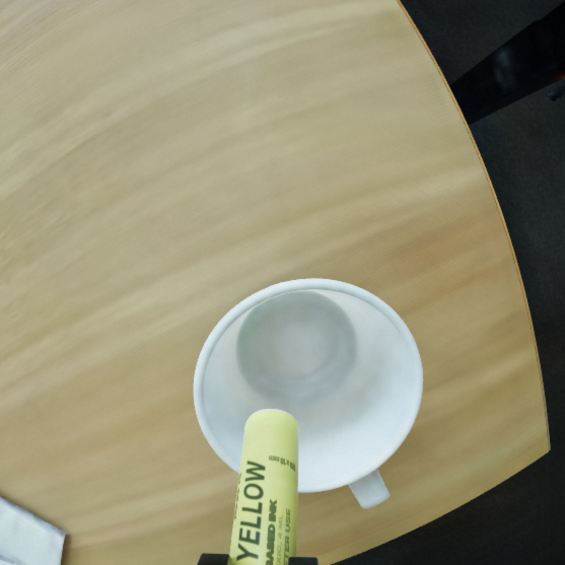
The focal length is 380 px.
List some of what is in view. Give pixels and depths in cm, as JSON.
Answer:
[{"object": "white cup", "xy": [347, 360], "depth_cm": 22.5}, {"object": "paper towel", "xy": [16, 532], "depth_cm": 23.2}]

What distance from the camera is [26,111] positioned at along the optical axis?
20.9 centimetres

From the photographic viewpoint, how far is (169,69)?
21.3 centimetres

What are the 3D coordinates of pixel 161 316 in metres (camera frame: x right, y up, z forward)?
(-0.076, -0.021, 0.229)

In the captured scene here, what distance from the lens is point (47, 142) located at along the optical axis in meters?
0.213

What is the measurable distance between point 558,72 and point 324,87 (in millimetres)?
427

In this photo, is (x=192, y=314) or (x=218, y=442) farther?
(x=192, y=314)

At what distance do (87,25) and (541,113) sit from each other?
1.277m

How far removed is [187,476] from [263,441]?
177 mm

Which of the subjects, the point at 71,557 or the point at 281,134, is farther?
the point at 71,557

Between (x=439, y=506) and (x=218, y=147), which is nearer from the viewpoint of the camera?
(x=218, y=147)

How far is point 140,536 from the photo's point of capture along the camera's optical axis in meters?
0.247

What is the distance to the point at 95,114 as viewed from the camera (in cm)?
21.3

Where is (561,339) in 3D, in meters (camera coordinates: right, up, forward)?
(0.946, -0.169, 1.035)

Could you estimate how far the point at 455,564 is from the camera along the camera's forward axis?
3.692 ft

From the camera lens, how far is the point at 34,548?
23.4 cm

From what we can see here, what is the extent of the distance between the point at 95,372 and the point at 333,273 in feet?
0.561

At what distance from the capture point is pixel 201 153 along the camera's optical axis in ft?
0.722
